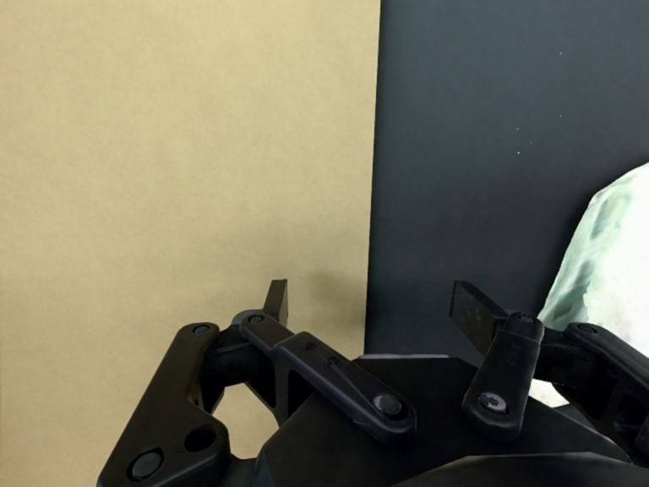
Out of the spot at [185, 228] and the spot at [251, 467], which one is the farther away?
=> My answer is the spot at [185, 228].
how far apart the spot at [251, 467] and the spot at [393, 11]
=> It's about 19.4 cm.
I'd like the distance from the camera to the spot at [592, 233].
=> 16.9 cm from the camera.
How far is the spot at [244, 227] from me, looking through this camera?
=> I'd say 17.5 cm.
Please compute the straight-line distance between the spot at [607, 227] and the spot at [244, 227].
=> Roughly 20.0 cm in a straight line.
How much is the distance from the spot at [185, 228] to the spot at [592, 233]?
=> approx 23.0 cm
